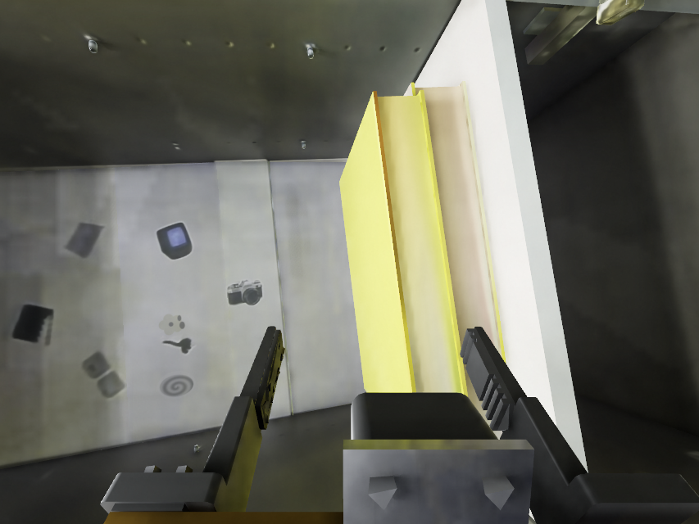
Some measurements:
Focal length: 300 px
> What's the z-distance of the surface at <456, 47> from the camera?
23.7cm
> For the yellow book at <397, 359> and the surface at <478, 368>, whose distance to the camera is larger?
The yellow book at <397, 359>
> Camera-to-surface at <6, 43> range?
21.3cm
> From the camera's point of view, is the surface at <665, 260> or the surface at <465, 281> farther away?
The surface at <665, 260>
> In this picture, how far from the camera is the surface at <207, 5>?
20.4cm
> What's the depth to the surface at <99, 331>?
39.0cm
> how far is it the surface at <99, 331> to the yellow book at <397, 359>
40.2cm
